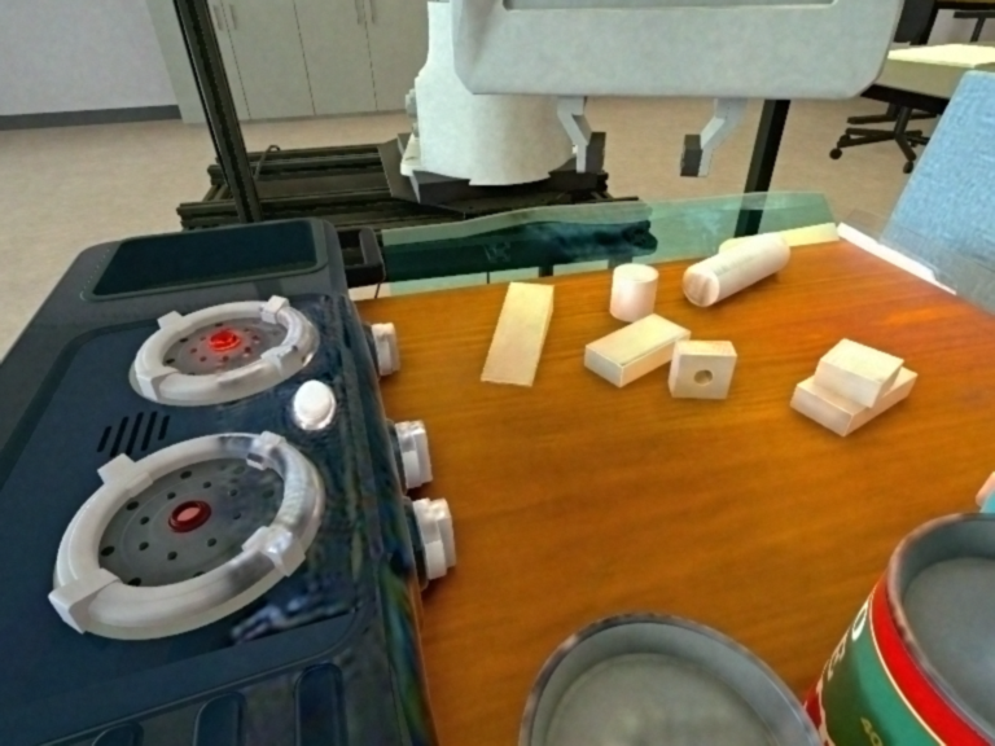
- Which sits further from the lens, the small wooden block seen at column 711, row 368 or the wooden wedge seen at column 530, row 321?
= wooden wedge
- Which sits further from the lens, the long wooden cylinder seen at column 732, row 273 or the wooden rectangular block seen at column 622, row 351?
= long wooden cylinder
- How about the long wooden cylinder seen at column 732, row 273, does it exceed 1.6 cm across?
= yes
